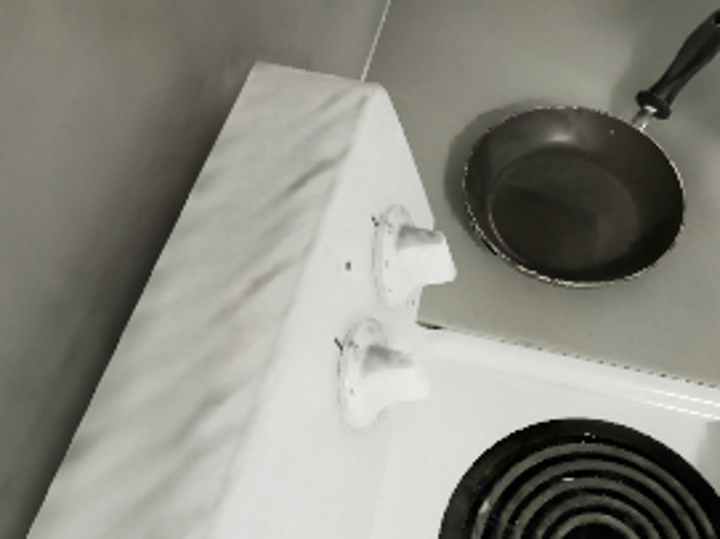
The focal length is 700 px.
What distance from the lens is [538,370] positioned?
0.573 meters

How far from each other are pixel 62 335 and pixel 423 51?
0.584 m

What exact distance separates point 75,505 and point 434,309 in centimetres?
39.5

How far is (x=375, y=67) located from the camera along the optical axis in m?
0.768

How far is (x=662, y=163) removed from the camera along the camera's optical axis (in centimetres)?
64.8

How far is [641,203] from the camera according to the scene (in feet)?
2.156

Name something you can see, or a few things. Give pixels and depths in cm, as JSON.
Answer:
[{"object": "black frying pan", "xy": [543, 224], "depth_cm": 65.0}]

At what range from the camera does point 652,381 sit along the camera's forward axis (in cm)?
55.7

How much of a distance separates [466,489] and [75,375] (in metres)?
0.326

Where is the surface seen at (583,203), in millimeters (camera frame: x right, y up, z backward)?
(215, 61, -661)

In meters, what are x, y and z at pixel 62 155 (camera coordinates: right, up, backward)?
(-0.105, 0.039, -0.272)

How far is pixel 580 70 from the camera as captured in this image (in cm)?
75.8

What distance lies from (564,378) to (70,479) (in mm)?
414

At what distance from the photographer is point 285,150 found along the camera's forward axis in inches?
13.87

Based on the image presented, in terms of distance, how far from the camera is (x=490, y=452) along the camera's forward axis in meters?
0.541
